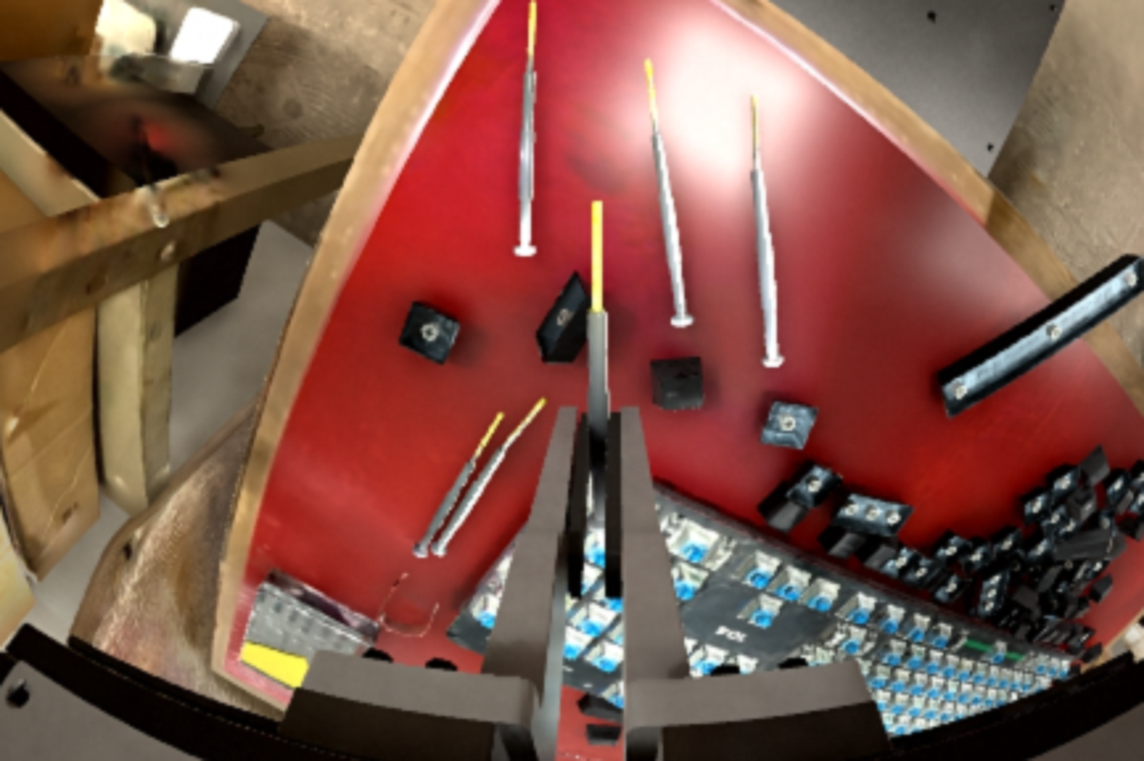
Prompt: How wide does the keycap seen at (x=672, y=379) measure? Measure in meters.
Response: 0.018 m

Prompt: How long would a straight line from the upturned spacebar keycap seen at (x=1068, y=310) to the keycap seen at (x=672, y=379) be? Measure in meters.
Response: 0.171 m

